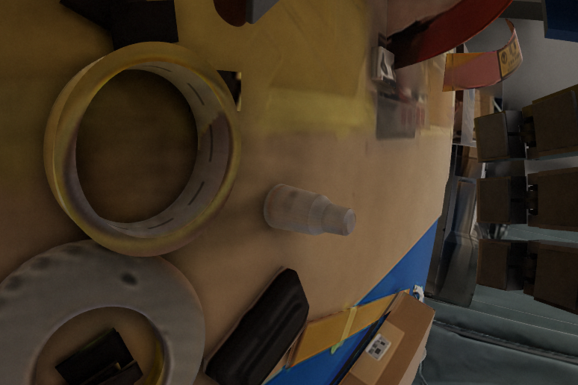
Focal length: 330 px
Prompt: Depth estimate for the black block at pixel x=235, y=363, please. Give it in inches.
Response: About 8.0 inches.

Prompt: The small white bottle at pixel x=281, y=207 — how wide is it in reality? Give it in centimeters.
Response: About 2.9 centimeters.

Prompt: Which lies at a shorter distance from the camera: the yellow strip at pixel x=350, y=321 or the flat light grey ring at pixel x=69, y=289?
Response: The flat light grey ring.

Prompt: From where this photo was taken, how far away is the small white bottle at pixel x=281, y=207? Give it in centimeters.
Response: About 21.6 centimeters.

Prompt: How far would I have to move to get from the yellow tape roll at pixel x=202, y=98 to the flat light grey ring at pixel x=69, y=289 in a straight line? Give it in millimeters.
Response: About 107 millimeters.

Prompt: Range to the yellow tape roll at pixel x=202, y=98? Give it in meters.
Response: About 0.150 meters.

